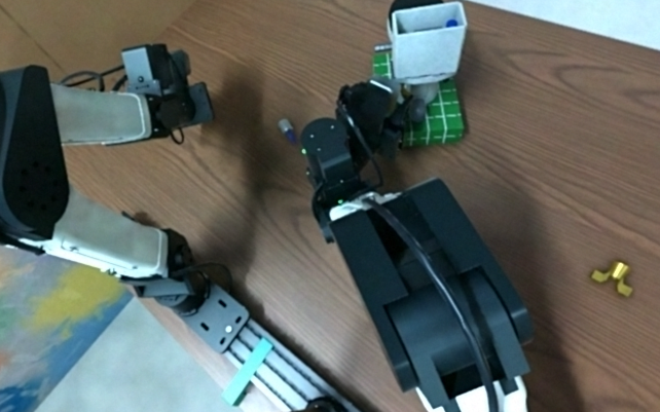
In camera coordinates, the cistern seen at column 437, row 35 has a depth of 19.6 inches.
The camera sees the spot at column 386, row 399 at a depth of 22.3 inches.
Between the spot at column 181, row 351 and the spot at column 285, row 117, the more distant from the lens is the spot at column 181, row 351.
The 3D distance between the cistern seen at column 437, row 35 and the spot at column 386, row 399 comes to 18.4 inches.
